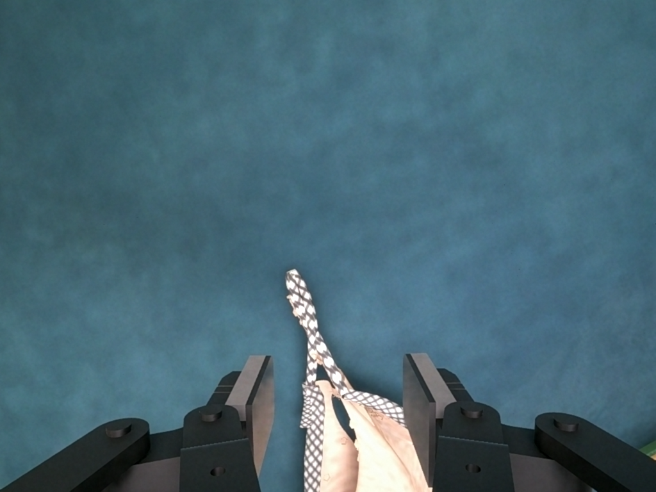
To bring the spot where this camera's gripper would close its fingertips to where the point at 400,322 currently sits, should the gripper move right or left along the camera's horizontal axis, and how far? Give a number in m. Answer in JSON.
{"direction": "right", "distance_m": 0.029}

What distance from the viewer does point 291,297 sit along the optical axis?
20.3 centimetres

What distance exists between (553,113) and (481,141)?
0.103ft

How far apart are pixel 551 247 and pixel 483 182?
0.042 m

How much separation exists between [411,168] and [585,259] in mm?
86

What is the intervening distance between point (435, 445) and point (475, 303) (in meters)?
0.105

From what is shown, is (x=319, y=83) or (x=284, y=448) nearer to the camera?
(x=319, y=83)

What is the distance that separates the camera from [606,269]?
20.9 centimetres

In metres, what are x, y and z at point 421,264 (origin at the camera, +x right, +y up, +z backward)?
(0.041, -0.008, -0.207)

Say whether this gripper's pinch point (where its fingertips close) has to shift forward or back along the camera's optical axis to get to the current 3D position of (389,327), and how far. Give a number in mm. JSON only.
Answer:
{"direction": "forward", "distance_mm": 64}

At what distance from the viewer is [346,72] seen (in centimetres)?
19.2

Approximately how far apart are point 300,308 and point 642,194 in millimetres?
153

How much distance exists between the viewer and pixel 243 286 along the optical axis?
20.7 cm

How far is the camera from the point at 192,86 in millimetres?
191

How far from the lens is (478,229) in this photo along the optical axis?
20.4cm

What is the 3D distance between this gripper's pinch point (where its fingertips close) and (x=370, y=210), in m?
0.082

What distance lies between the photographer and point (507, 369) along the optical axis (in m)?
0.217

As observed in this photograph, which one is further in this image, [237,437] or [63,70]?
[63,70]

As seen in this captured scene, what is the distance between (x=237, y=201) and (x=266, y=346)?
2.58 inches

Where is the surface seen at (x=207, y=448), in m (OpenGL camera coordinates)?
(-0.021, -0.036, -0.085)

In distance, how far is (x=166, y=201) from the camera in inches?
7.86

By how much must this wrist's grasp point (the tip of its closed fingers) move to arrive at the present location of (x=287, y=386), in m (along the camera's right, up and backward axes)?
(-0.022, -0.019, -0.069)

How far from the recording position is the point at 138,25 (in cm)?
18.7

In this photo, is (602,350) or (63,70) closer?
(63,70)

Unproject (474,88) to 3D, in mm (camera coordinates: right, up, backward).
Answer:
(59, 64, -194)

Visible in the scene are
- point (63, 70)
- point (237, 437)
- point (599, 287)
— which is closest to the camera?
point (237, 437)

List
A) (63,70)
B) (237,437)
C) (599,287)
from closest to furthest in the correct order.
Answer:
(237,437)
(63,70)
(599,287)
